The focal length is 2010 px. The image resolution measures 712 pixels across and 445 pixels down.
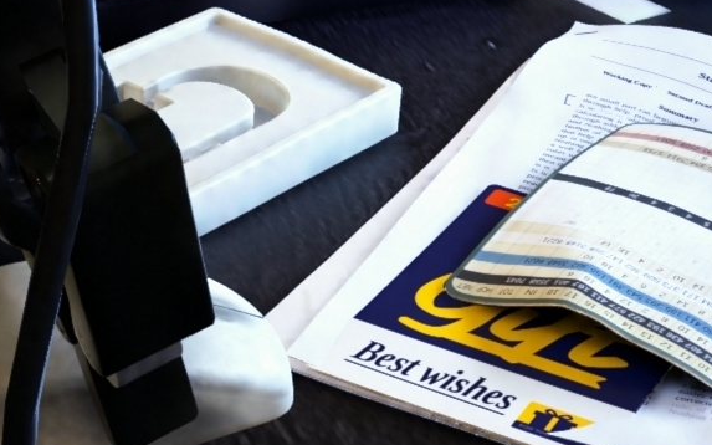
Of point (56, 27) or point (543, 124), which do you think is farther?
point (543, 124)

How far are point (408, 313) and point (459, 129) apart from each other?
13.5cm

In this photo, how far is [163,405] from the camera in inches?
18.26

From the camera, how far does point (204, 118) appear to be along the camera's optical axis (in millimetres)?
692

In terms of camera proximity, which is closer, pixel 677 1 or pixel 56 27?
pixel 56 27

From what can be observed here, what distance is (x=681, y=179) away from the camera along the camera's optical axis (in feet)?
2.265

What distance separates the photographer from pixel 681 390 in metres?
0.595

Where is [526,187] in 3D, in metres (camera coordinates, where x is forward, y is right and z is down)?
(0.697, 0.059, -0.012)

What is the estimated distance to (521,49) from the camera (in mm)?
800

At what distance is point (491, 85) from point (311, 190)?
11.4cm

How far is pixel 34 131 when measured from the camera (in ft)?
1.334

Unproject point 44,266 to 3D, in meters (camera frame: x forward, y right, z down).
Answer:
(0.310, -0.048, 0.007)

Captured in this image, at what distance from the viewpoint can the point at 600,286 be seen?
61.9 cm

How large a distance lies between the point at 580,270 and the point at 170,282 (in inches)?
9.50

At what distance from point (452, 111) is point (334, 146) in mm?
68

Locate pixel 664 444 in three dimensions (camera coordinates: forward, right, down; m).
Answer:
(0.564, 0.086, 0.062)

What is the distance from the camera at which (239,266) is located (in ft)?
2.105

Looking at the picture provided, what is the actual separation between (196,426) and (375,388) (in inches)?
4.32

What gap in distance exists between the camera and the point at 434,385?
1.919ft

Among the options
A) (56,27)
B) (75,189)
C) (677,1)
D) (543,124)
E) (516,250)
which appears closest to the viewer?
(75,189)

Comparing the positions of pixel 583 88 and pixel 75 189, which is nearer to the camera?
pixel 75 189

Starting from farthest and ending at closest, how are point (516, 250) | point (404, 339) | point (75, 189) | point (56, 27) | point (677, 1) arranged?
1. point (677, 1)
2. point (516, 250)
3. point (404, 339)
4. point (56, 27)
5. point (75, 189)

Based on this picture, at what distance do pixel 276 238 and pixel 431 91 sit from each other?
0.422 feet
